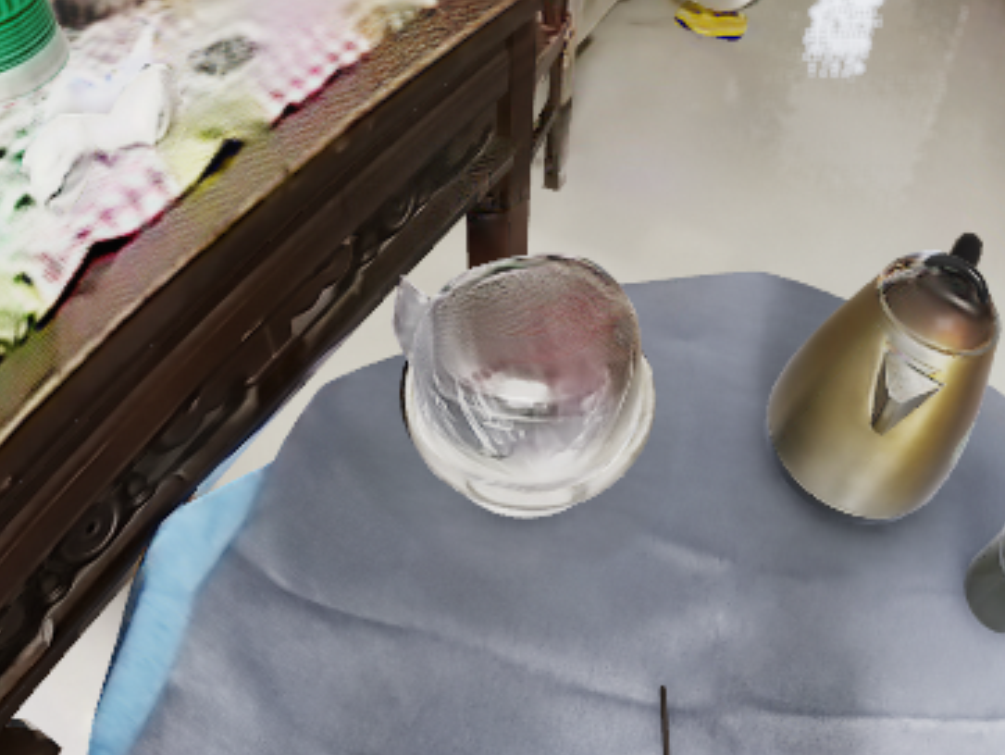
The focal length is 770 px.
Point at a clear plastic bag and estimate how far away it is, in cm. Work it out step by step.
Position in the image: (537, 389)
Edge pixels: (414, 396), (641, 353)
Size in the image = √((641 − 414)² + (396 − 353)²) = 231 px
True size ≈ 15.5 cm
Depth = focal length × true size / size in the image = 770 × 15.5 / 231 = 51.7 cm
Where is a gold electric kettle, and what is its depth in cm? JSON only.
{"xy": [925, 315], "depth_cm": 43.1}
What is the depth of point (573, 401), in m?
0.475
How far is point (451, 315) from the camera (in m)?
0.509
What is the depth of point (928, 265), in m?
0.442
